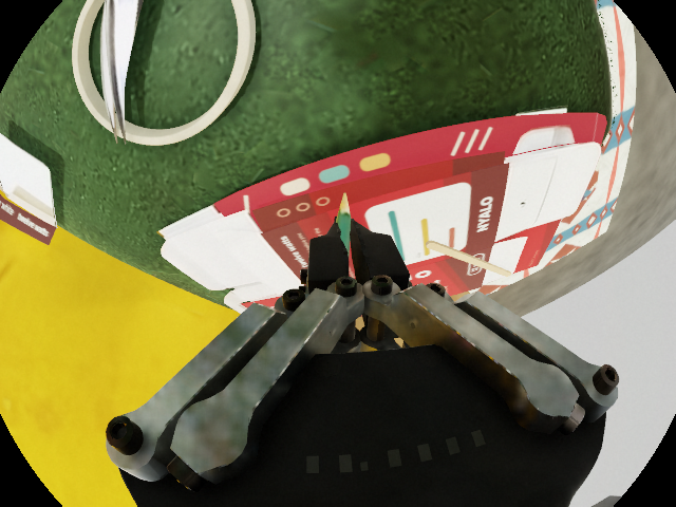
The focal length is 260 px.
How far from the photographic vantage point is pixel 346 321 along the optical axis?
0.061m

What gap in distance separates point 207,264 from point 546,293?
1.596 metres

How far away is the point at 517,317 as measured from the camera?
0.043 m

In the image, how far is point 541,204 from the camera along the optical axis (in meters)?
0.124

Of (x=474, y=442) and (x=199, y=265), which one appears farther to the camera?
(x=199, y=265)

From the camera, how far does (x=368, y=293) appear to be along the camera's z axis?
0.208 feet

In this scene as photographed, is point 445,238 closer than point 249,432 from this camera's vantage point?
No

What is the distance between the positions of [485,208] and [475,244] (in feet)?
0.111

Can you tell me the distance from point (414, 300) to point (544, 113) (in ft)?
0.395

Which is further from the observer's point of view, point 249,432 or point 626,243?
point 626,243

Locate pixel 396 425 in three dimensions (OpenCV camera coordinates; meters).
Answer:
(0.009, 0.026, 0.033)

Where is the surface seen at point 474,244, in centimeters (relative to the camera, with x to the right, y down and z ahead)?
(8.9, -0.6, 15.2)

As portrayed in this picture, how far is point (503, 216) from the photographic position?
13.3 centimetres

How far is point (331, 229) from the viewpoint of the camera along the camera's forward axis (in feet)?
0.345

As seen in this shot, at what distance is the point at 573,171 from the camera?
0.104 m

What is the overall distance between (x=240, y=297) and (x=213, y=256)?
58mm

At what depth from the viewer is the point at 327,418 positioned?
3.4 cm

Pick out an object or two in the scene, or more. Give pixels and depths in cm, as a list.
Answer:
- narrow beige wooden stick (474, 260): 16.3 cm
- beige ring (150, 136): 8.6 cm
